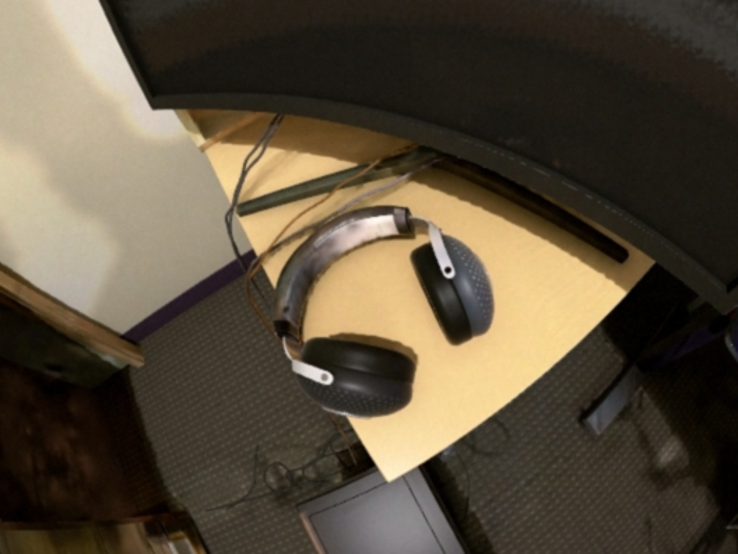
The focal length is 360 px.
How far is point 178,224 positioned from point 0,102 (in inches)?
25.56

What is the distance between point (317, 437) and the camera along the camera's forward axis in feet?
3.39

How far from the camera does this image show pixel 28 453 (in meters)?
0.63

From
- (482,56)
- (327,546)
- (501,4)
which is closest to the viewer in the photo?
(501,4)

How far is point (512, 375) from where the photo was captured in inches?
13.09

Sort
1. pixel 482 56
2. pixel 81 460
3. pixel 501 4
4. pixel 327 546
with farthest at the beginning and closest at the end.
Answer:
pixel 81 460 > pixel 327 546 > pixel 482 56 > pixel 501 4

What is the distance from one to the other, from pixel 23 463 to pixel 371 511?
1003mm

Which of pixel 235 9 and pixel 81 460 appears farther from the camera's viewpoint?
pixel 81 460

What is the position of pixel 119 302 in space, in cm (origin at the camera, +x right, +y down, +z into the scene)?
(-88.0, 8.9, 105.7)

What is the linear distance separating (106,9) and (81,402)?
4.445ft

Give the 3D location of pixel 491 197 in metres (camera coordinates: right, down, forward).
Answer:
(0.155, -0.099, 0.431)

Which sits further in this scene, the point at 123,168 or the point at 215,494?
the point at 215,494

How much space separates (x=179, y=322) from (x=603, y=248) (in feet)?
4.57

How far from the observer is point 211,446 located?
1046 millimetres

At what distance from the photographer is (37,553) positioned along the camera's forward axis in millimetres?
330

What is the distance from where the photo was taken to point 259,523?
0.91 m

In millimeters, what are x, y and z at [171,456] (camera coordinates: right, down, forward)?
(-697, 646, 1037)

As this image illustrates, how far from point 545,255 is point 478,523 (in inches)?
34.81

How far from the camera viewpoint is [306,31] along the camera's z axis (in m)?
0.27

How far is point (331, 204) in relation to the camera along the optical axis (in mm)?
457

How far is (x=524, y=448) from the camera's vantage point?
3.065 ft

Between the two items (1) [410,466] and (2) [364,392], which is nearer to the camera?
(2) [364,392]

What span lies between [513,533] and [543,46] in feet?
3.76
